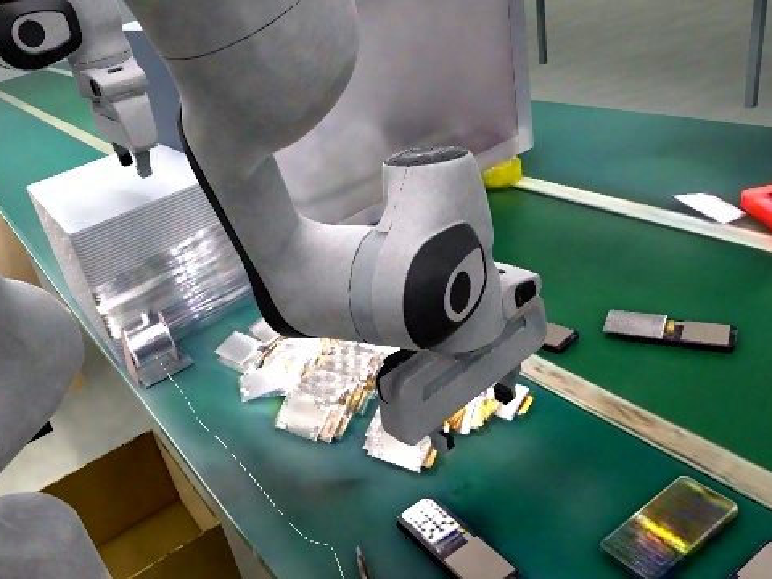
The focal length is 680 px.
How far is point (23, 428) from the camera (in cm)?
44.7
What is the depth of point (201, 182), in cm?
48.4
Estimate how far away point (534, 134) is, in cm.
159.2
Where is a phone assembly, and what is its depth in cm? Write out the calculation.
Pixel: (465, 544)
Edge pixels: (440, 569), (473, 531)
Size in pixels = sqrt((473 - 440)**2 + (569 - 531)**2) = 50 px
Physical size ~ 5.2 cm
Distance = focal length * physical size / size in pixels = 680 * 5.2 / 50 = 70.7 cm
